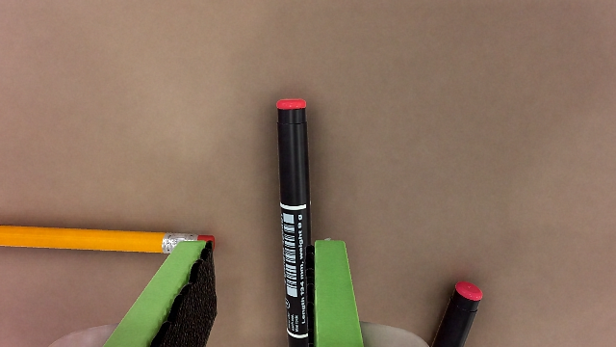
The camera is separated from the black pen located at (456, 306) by 0.126 meters.
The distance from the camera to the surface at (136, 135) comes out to 0.117 meters.
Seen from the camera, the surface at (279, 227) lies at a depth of 0.126 meters.
